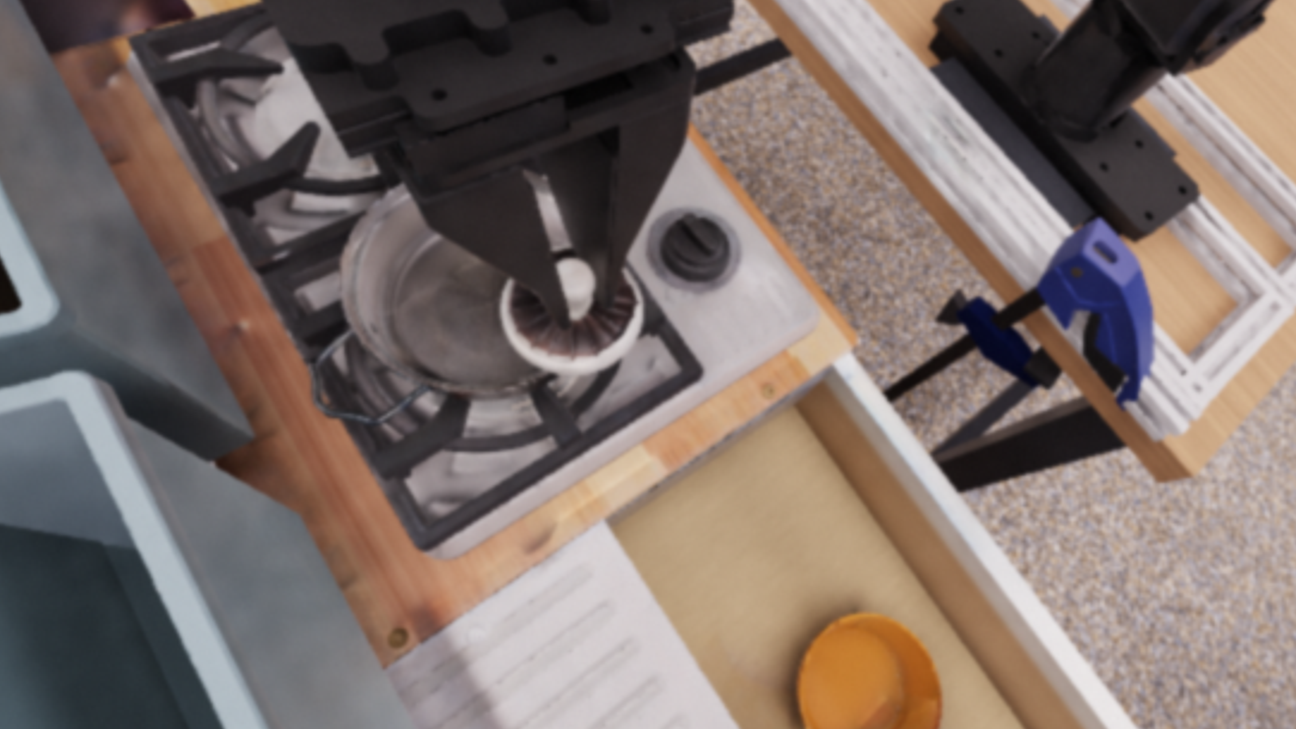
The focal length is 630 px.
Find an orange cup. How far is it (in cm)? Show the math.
Location: (842, 691)
Opposite edges: (803, 720), (936, 675)
Span in pixels = √((936 - 803)² + (720 - 675)²) = 140 px
Actual span ≈ 7.7 cm
Depth = focal length × actual span / span in pixels = 630 × 7.7 / 140 = 34.6 cm
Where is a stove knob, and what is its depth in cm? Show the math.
Location: (701, 254)
Opposite edges: (665, 233), (727, 265)
Span in pixels = √((727 - 665)² + (265 - 233)²) = 70 px
Actual span ≈ 3.5 cm
Depth = focal length × actual span / span in pixels = 630 × 3.5 / 70 = 31.5 cm
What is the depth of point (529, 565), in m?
0.26
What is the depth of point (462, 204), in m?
0.12
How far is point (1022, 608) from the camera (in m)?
0.32
